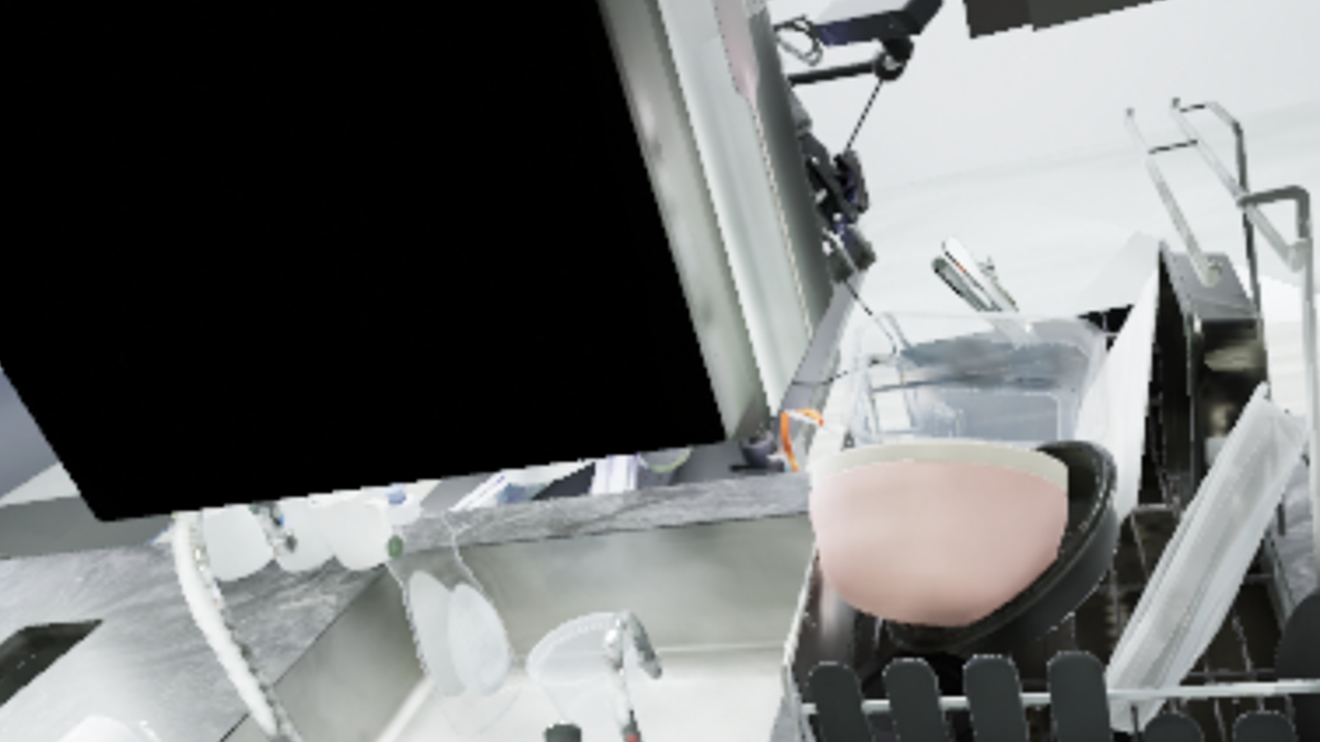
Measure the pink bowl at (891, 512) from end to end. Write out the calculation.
Actual size ≈ 13.6 cm
Opposite edges: (815, 542), (1060, 542)
Size in the image = 1060 - 815 = 245 px
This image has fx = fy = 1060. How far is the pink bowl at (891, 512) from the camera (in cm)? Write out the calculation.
Depth = focal length × actual size / size in the image = 1060 × 13.6 / 245 = 58.8 cm
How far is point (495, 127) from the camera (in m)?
0.348
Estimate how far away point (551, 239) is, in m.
0.364
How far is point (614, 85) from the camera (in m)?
0.332
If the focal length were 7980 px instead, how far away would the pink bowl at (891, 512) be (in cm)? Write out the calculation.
Depth = focal length × actual size / size in the image = 7980 × 13.6 / 245 = 443.0 cm
